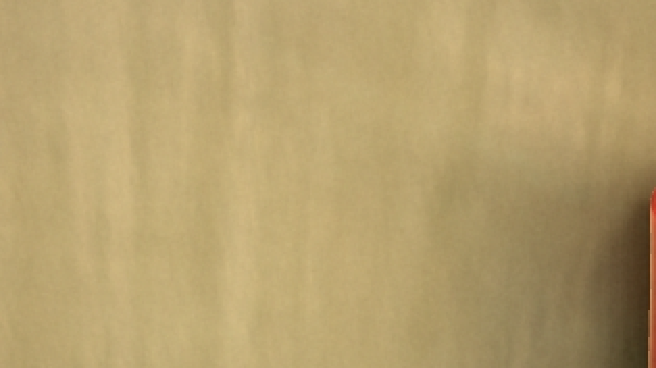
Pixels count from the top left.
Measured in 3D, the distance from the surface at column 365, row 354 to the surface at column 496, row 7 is 47 millimeters.
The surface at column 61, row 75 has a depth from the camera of 179 millimeters.
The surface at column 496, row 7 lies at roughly 171 millimeters from the camera.
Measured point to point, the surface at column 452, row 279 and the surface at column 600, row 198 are 20 millimeters apart.
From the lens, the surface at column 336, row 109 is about 178 millimeters away.
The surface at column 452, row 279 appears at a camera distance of 187 millimeters.
